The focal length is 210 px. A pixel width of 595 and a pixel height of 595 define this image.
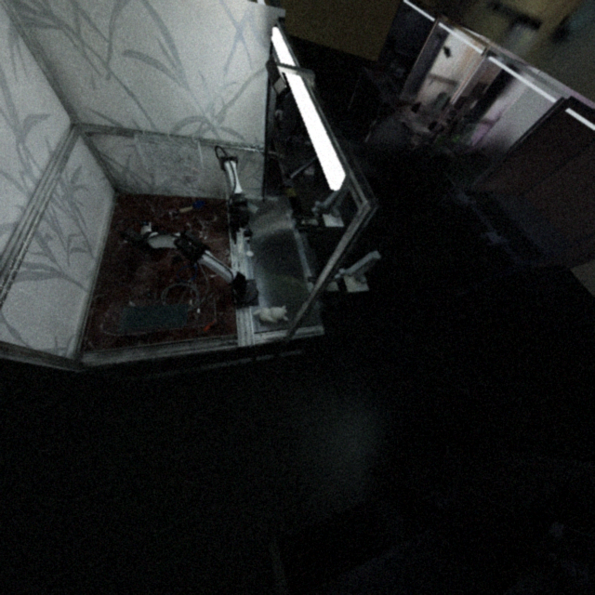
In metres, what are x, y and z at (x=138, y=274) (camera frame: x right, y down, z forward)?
(-0.912, -0.130, 1.175)

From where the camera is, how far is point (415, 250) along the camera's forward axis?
1.842 metres

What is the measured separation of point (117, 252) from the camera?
120.8 centimetres

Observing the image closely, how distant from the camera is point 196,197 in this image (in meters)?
1.546

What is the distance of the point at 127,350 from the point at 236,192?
3.328 feet

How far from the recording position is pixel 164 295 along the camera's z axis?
3.791 ft

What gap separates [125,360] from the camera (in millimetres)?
1011

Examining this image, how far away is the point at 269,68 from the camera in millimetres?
664

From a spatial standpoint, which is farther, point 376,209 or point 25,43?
point 25,43

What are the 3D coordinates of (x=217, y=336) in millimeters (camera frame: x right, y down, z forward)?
(-438, 210, 1119)

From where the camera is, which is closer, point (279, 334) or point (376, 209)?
point (376, 209)

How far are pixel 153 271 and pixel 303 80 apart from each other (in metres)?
1.158

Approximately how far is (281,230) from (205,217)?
54.8 cm

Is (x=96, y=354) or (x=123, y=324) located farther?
(x=96, y=354)

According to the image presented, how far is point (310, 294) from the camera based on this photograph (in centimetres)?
77.3

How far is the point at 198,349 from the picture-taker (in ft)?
3.662

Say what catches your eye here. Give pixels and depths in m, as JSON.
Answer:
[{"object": "white plush rabbit", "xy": [281, 311], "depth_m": 1.203}]

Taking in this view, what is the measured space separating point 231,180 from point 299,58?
61.2 centimetres
